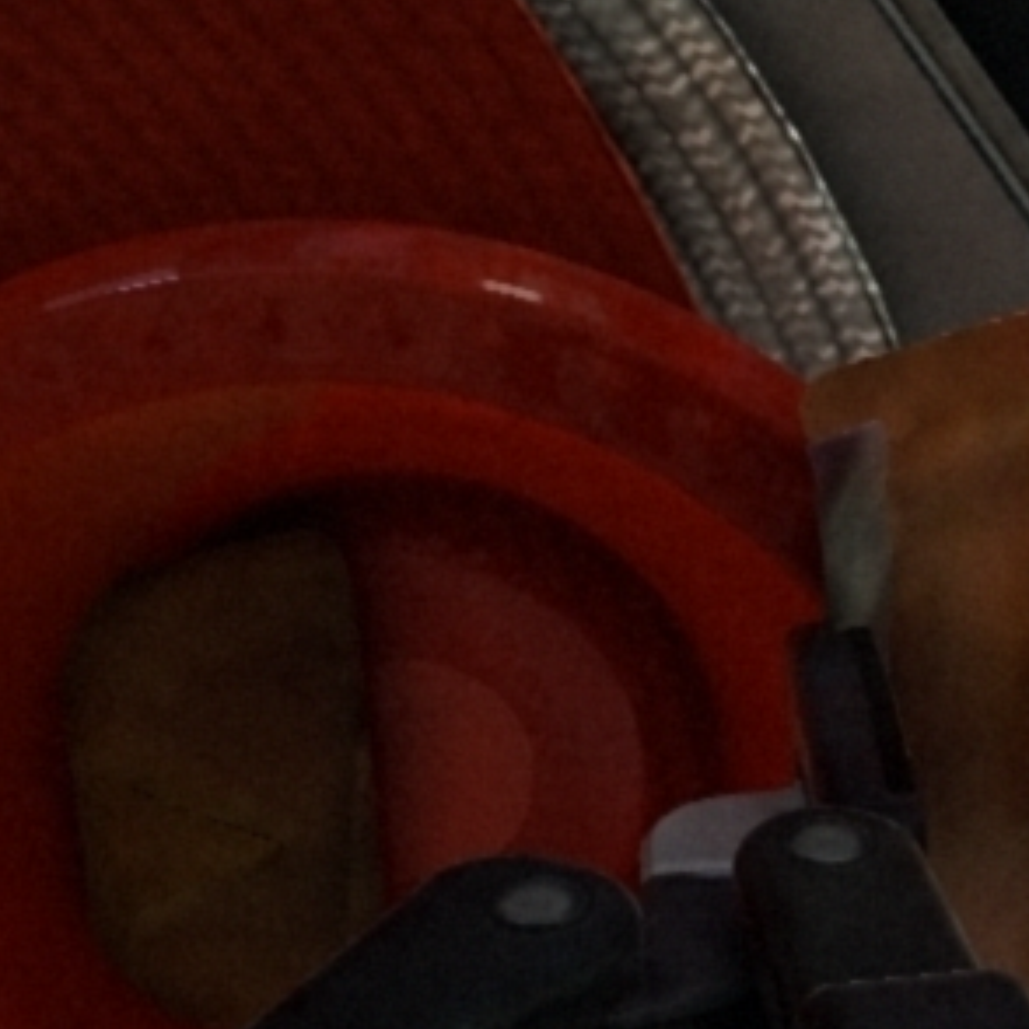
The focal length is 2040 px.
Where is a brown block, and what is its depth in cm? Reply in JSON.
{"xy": [250, 810], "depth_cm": 24.2}
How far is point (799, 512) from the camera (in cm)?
18.2
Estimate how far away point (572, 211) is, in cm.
22.5
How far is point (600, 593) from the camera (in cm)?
24.1
